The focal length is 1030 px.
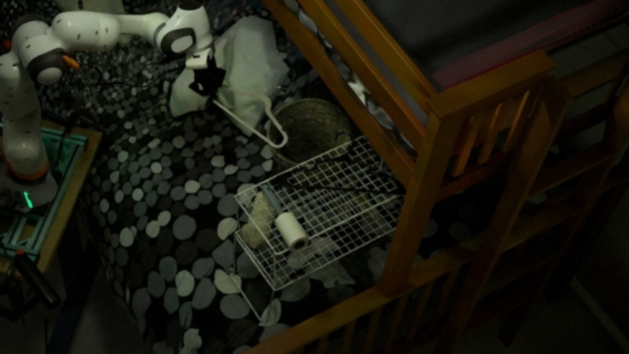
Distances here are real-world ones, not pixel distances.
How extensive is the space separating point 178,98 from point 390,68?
4.147 feet

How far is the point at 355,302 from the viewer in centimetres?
312.5

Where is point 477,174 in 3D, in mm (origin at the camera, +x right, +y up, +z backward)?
(444, 6, -2809)

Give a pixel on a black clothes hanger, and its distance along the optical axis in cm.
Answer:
[401,191], 309.6 cm

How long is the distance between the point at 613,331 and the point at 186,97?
1962mm

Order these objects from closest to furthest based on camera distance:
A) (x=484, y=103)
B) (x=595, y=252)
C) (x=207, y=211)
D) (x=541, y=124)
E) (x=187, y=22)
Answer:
(x=484, y=103), (x=541, y=124), (x=187, y=22), (x=207, y=211), (x=595, y=252)

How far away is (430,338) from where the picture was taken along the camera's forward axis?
3.76 m

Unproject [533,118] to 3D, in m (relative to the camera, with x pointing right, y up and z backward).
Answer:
(0.573, 0.153, -2.690)

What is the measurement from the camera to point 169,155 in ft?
11.60

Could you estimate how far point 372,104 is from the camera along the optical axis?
276.3cm

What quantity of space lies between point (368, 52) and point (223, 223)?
943mm

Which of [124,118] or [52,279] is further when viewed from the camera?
[52,279]

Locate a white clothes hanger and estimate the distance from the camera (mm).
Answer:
[271,116], 3174 mm

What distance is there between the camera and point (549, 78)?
257.5cm

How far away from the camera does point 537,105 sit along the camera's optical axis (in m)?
2.65

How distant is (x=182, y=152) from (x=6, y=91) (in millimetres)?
817

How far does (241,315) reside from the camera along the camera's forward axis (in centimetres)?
322.5

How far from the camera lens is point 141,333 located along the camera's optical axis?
3531 mm

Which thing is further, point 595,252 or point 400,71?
point 595,252
